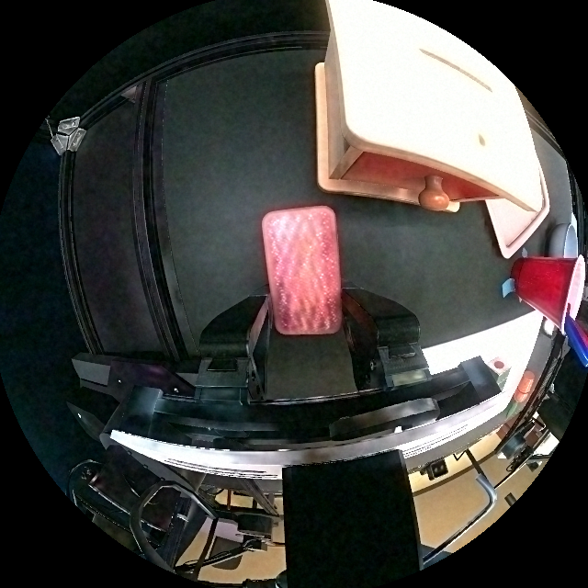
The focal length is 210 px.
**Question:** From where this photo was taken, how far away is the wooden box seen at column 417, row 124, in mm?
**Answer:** 54

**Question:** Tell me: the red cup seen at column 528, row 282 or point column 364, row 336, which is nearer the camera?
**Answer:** point column 364, row 336

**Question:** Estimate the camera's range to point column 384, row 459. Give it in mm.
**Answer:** 31

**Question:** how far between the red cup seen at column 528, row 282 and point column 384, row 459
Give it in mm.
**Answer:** 308

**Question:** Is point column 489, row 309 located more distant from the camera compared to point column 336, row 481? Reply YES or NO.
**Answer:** YES

